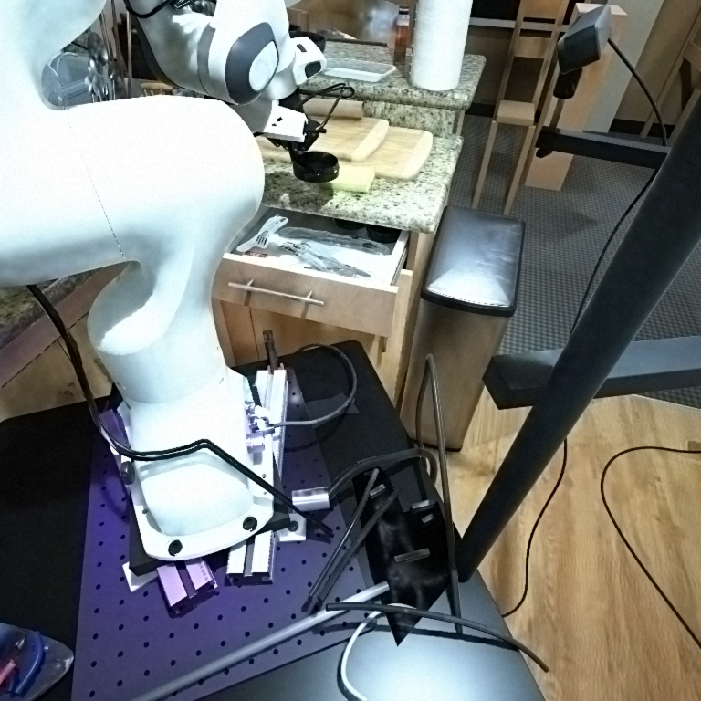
If I'm looking through this camera, how far away is the white paper towel roll at (445,36)? No need to be exact. Don't use digits.
Answer: one hundred six centimetres
What's the range from the camera to the clear plastic container at (338,64)? No need to be exact. Don't use digits.
Answer: one hundred thirty centimetres
So is point (532,629) further from the camera than 47 centimetres, would you say?
Answer: yes
From where this photo was taken, how far away is point (460,364)? No need to be exact. Don't use digits.
Answer: one hundred eighteen centimetres
In terms of depth, which comes first from the camera: point (513,465) or the cutting board at (390,163)?
Answer: point (513,465)
How far from the camera would you say point (445,16) is? No need to be exact. Don't use digits.
Answer: one hundred four centimetres
